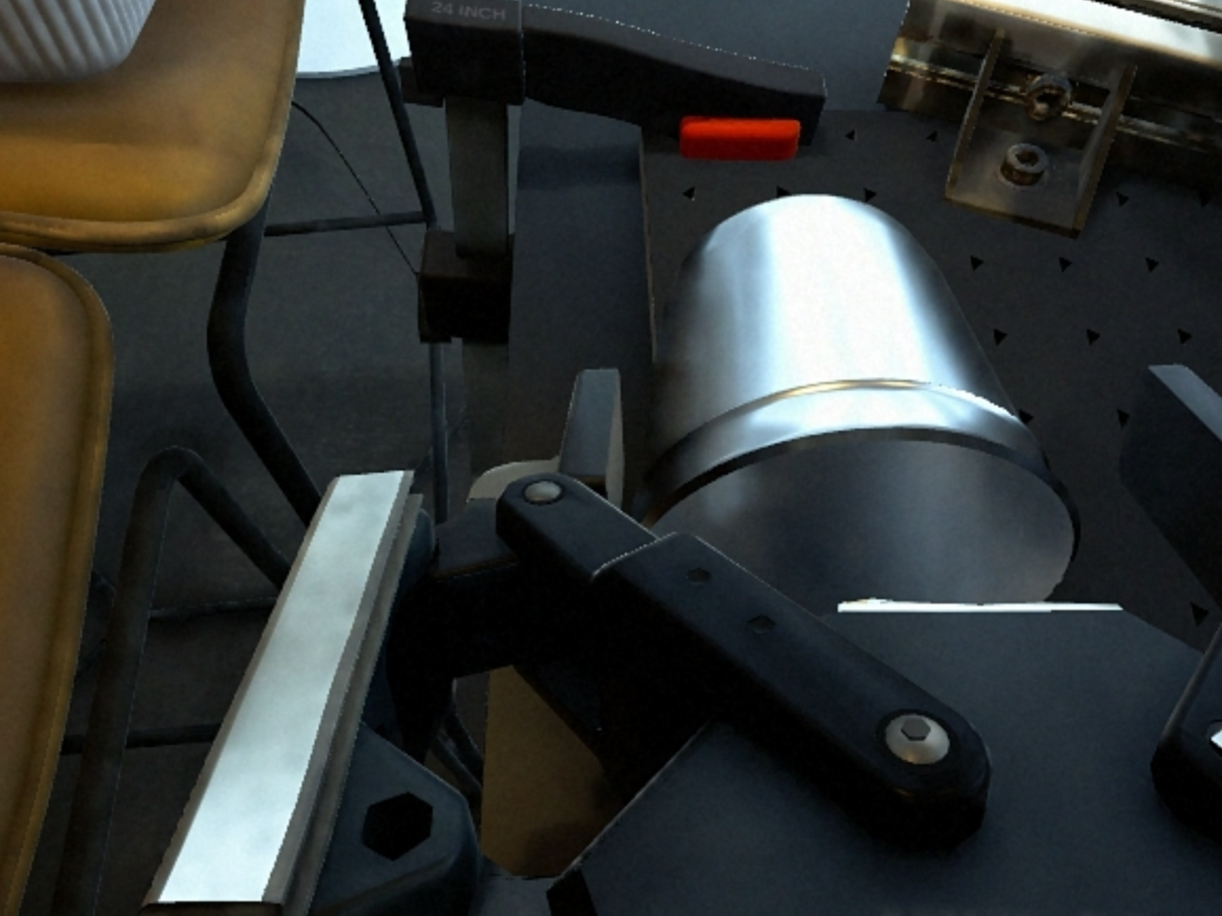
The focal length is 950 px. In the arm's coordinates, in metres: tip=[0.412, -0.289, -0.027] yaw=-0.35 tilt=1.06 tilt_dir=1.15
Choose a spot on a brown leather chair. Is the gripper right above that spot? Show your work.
Brown leather chair: pixel (100, 155)
Spot straight below the gripper: (805, 502)
Gap right in the picture ≈ -0.186 m
Gap up in the picture ≈ 0.097 m
Picture right, in the arm's axes = (cos(yaw), sin(yaw)) = (cos(-0.35), sin(-0.35)) = (0.939, -0.343)
Picture up, in the arm's axes = (-sin(yaw), cos(yaw)) = (0.343, 0.939)
Move = gap right · picture right + gap up · picture up = -0.186 · (0.939, -0.343) + 0.097 · (0.343, 0.939) = (-0.141, 0.155) m
New position = tip + move = (0.412, -0.289) + (-0.141, 0.155) = (0.271, -0.134) m
Length of the move = √((-0.141)² + 0.155²) = 0.210 m
Lined up (within 0.02 m)? 0.210 ≥ 0.02, so no
